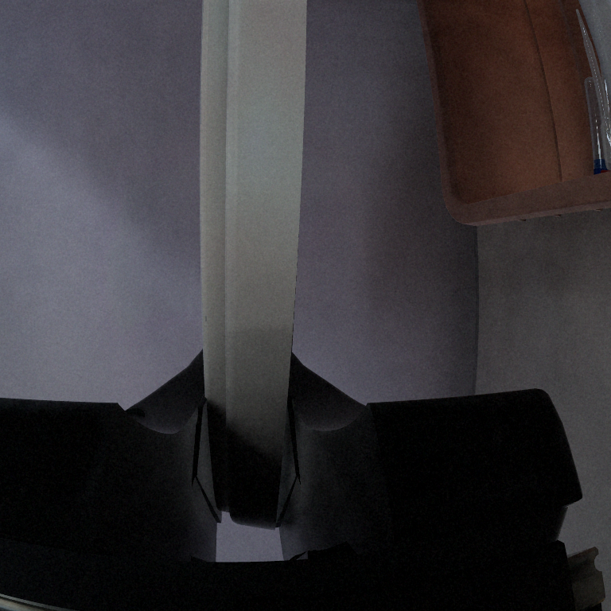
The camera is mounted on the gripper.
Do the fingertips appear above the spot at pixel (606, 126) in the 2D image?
No
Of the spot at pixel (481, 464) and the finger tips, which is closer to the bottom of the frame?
The spot at pixel (481, 464)
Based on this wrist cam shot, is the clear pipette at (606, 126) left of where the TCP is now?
No
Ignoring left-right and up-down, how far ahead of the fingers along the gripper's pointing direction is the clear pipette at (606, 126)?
Approx. 13.6 centimeters
